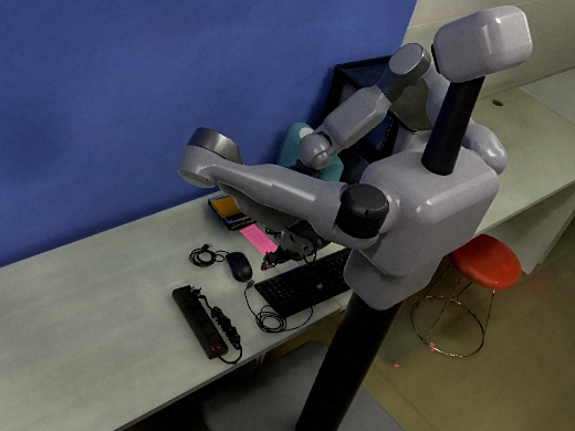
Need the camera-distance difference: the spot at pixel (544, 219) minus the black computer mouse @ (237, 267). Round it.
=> 133 cm
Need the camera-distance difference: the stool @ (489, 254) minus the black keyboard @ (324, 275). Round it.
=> 79 cm
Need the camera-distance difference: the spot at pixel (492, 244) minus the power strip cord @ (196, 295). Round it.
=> 104 cm
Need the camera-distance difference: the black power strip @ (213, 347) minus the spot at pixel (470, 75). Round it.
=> 40 cm
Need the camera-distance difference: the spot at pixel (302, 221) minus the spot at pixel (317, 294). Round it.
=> -32 cm
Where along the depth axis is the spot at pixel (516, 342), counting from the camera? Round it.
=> 301 cm
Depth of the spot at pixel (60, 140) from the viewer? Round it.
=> 162 cm
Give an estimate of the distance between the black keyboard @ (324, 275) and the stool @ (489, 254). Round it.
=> 108 cm
